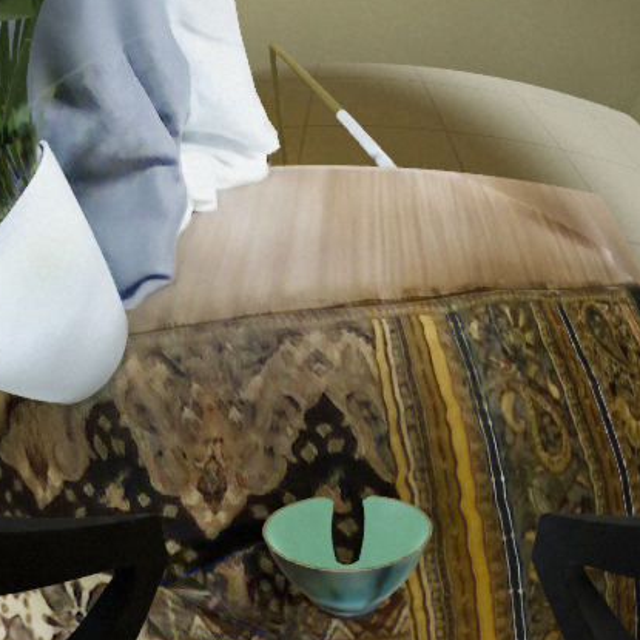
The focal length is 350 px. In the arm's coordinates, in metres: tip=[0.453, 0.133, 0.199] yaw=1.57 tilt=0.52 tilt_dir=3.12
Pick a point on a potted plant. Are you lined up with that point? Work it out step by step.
Potted plant: at (39, 282)
Where the gripper would land: (345, 527)
Error right in the picture ≈ -0.156 m
Error up in the picture ≈ 0.093 m
Picture right, in the arm's axes = (cos(yaw), sin(yaw)) = (cos(1.57), sin(1.57)) = (0.001, 1.000)
Picture up, in the arm's axes = (-sin(yaw), cos(yaw)) = (-1.000, 0.001)
Move = error right × picture right + error up × picture up = -0.156 × (0.001, 1.000) + 0.093 × (-1.000, 0.001) = (-0.093, -0.156) m
Goal = tip + move = (0.453, 0.133) + (-0.093, -0.156) = (0.360, -0.023) m
Distance to move = √((-0.093)² + (-0.156)²) = 0.182 m
Lined up (within 0.02 m)? 0.182 ≥ 0.02, so no
